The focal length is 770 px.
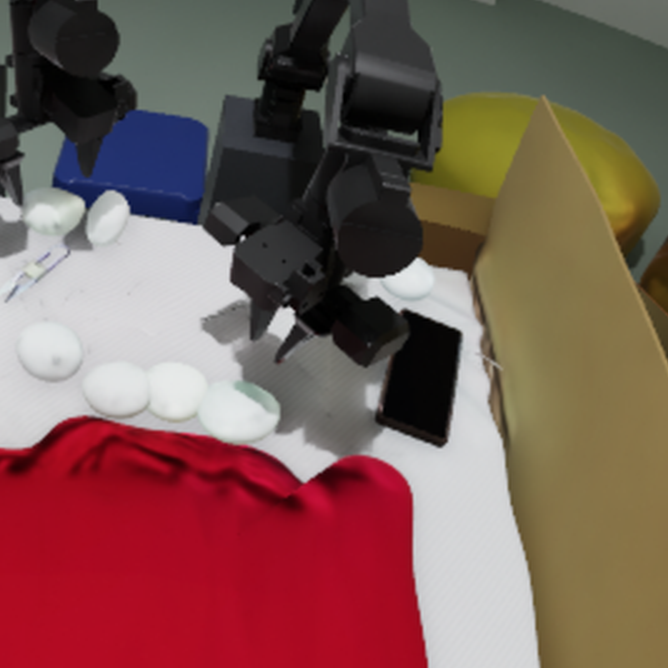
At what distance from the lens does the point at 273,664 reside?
512mm

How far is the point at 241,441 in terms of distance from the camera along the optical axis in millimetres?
652

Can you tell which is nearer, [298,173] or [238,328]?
[238,328]

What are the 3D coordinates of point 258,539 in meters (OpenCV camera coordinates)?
(-0.056, 0.158, 0.577)

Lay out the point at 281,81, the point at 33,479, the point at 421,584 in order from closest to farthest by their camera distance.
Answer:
the point at 33,479 < the point at 421,584 < the point at 281,81

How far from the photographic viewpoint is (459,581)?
649 millimetres

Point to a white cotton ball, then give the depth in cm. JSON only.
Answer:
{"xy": [43, 351], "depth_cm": 62.7}

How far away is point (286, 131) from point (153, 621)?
701 mm

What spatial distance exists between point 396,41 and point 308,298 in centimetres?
19.6

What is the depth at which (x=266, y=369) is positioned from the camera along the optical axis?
744 mm

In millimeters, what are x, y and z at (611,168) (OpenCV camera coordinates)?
(729, -426, 1898)

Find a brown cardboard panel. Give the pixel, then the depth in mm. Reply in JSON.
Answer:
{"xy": [579, 419], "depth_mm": 662}

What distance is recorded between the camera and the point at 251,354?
75.1 cm

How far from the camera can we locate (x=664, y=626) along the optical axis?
49.5cm

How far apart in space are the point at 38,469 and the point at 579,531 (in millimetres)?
454

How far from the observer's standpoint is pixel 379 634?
564 mm

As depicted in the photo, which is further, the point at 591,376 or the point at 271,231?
the point at 591,376

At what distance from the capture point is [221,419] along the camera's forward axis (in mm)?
649

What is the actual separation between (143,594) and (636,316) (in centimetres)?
43.9
